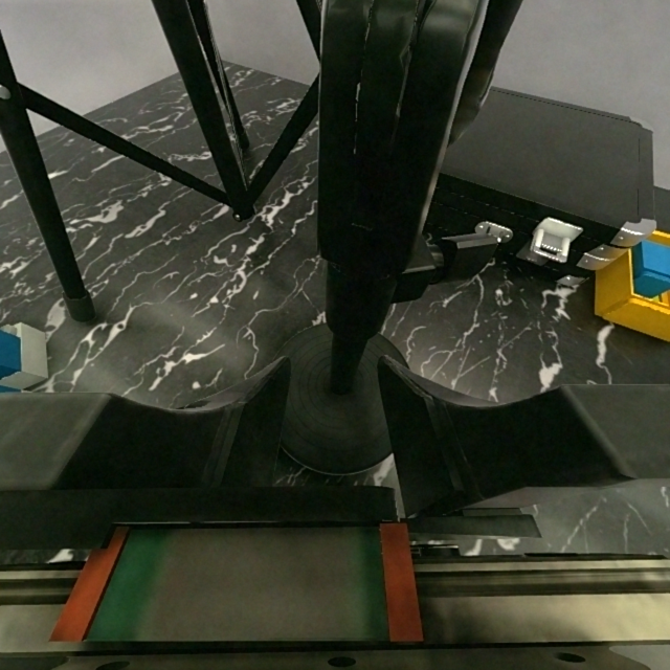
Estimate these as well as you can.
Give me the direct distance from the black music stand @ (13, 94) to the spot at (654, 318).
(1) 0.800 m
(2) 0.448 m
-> 2
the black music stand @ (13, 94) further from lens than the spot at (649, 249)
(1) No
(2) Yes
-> 1
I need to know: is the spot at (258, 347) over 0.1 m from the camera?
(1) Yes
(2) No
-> 1
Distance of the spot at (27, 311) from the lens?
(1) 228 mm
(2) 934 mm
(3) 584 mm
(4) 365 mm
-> 1
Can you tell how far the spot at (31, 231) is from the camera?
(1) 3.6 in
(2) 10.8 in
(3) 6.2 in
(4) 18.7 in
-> 2
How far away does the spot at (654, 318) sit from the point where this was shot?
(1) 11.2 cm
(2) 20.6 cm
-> 2
